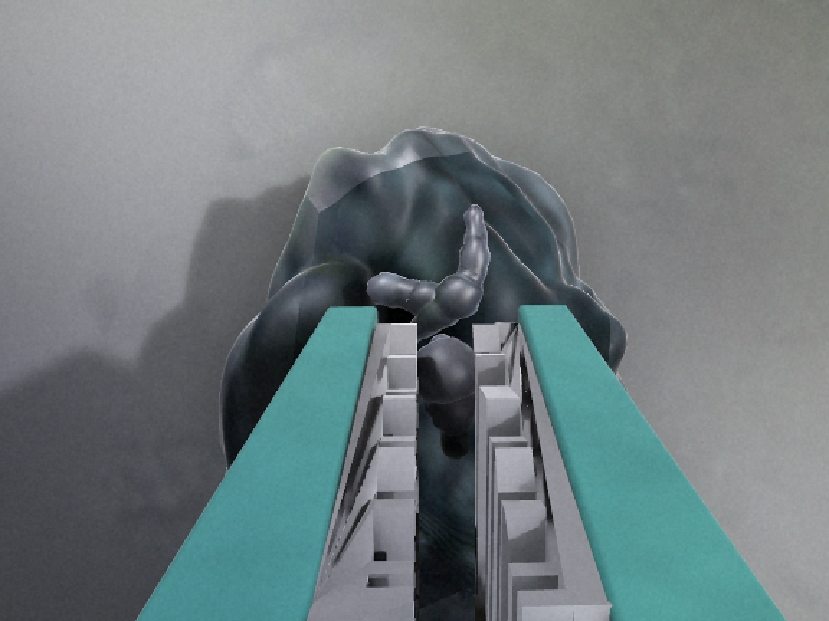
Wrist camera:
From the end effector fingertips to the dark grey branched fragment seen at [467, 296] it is 2.5 centimeters.
